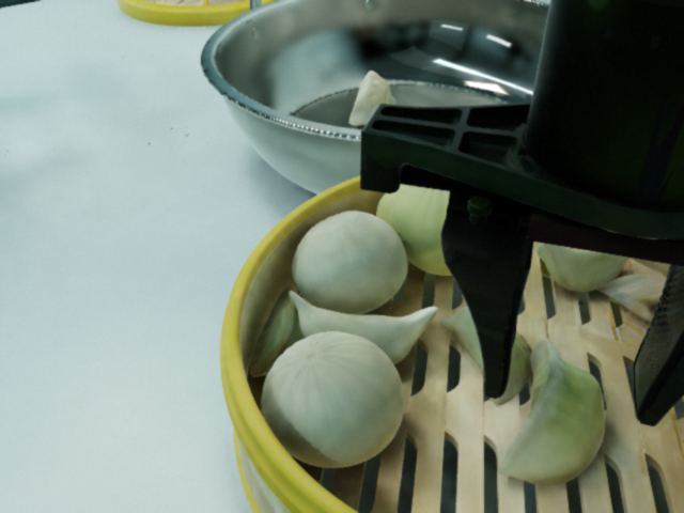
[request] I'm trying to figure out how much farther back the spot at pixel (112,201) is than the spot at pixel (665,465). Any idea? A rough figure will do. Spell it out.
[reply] nineteen centimetres
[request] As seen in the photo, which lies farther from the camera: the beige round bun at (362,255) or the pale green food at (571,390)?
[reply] the beige round bun
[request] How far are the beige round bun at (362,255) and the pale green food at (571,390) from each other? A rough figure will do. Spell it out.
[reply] nine centimetres
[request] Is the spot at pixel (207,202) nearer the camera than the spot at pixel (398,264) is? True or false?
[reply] false
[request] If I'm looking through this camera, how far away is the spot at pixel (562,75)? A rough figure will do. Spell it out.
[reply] fifteen centimetres
